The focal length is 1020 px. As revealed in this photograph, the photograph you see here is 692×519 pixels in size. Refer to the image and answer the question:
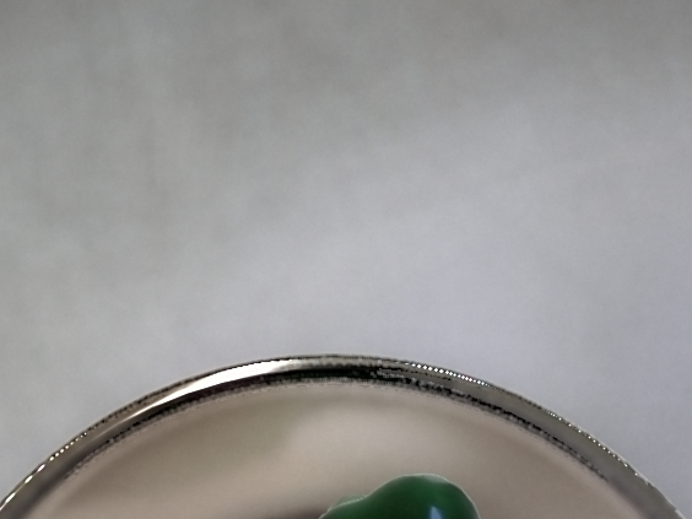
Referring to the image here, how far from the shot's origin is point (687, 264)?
0.298 metres

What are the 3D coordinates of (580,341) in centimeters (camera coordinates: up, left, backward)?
(-2.3, -6.6, -29.2)

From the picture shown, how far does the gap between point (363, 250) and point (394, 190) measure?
0.020 metres

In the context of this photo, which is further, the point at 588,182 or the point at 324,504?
the point at 588,182

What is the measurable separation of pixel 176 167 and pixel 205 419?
0.097 m

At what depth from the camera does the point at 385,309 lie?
290mm

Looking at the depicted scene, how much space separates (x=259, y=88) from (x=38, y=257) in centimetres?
8.1

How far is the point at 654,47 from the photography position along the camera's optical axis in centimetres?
31.0

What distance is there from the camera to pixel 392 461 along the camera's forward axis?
0.260m

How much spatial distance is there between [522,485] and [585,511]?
0.69 inches

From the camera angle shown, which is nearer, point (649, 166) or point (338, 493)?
point (338, 493)

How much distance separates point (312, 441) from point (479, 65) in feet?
0.408

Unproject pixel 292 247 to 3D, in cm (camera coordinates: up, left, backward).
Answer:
(0.3, 1.5, -29.2)

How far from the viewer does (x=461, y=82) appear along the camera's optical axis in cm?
30.5

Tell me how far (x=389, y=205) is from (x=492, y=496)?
0.089 meters

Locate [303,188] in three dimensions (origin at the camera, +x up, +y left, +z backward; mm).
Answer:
(21, 12, -296)

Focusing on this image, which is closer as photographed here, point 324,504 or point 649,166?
point 324,504

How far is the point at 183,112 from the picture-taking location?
0.299m

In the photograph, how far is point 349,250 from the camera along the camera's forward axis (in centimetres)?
29.3

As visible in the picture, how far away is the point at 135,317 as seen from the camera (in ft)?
0.938

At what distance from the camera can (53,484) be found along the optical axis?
0.204 m
